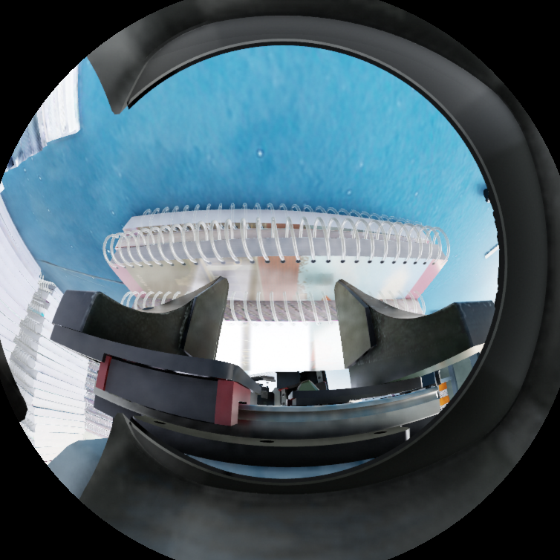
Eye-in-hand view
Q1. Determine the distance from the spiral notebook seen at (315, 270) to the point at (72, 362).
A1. Around 24.0 inches.

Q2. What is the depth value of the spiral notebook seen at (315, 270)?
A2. 5.7 inches.

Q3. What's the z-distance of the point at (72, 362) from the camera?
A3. Approximately 11.7 inches.

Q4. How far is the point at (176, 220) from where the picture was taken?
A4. It's roughly 6.1 inches from the lens.

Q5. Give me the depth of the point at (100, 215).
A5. It's roughly 6.1 inches from the lens.

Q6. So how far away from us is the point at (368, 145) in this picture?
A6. Looks like 4.7 inches.

